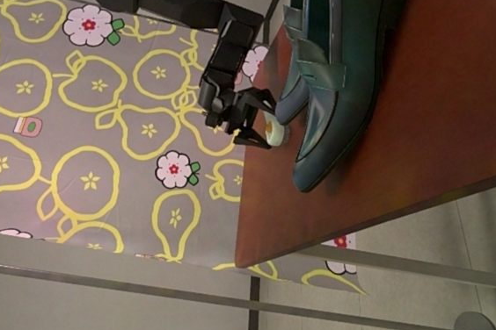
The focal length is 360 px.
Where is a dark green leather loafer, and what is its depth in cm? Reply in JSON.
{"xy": [338, 113], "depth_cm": 43.5}
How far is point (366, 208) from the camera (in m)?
0.41
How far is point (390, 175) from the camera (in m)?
0.38
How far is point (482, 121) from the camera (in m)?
0.28
